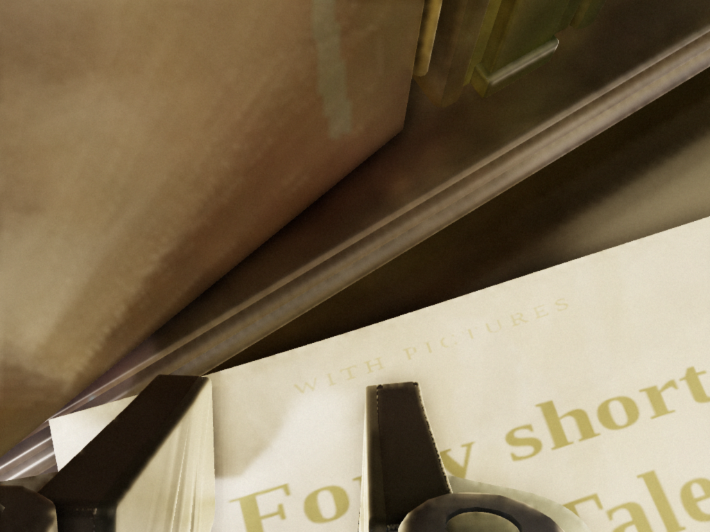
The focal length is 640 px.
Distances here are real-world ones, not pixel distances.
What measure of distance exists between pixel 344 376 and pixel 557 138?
74mm

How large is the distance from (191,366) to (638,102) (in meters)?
0.113

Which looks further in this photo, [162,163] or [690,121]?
[690,121]

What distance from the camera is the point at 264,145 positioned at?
98mm

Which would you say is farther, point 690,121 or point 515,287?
point 690,121

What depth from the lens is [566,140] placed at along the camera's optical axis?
0.465 feet

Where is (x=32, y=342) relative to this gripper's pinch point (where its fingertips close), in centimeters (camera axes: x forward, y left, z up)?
(0.4, 3.8, 1.4)

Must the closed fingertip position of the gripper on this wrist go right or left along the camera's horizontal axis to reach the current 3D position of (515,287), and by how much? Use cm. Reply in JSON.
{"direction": "right", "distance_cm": 3.8}

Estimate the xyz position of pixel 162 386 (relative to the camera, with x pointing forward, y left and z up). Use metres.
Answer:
(0.081, 0.024, -0.015)

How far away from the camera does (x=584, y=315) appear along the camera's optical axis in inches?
4.42

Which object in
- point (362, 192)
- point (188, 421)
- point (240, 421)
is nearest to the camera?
point (188, 421)

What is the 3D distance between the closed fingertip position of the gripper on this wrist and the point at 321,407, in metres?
0.016

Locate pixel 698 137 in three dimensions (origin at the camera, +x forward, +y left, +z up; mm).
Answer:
(145, -77, 29)

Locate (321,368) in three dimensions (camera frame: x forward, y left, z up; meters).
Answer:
(0.107, 0.006, -0.017)

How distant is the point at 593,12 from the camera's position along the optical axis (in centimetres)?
14.2

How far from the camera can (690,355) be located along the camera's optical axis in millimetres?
111

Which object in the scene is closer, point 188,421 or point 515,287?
point 188,421

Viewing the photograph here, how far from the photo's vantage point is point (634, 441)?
0.106 meters

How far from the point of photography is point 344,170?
0.132 meters

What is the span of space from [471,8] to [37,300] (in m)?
0.082

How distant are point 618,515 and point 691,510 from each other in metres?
0.012

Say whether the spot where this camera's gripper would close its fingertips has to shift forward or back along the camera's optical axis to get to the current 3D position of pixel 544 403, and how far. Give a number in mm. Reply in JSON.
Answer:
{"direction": "forward", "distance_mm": 18}

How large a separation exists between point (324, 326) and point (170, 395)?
2.22 inches

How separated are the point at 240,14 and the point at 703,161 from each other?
11.6 cm

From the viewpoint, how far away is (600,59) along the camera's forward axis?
0.144m

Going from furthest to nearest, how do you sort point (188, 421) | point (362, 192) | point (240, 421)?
point (362, 192)
point (240, 421)
point (188, 421)

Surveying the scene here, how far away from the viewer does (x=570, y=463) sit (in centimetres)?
10.5
